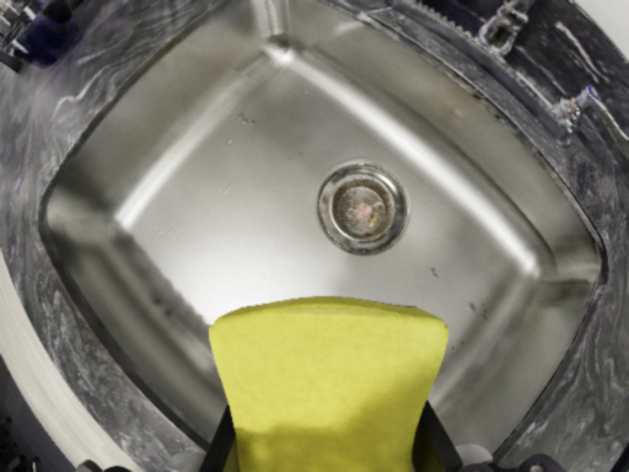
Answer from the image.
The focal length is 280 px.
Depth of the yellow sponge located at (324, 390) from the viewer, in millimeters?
Somewhere near 74 mm.
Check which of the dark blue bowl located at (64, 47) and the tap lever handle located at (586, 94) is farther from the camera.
The dark blue bowl is farther.
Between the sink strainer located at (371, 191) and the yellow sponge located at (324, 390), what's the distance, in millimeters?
That's roughly 309 mm.
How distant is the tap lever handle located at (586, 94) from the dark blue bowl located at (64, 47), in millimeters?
approx 622 mm
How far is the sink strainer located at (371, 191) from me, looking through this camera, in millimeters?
Somewhere near 355 mm.
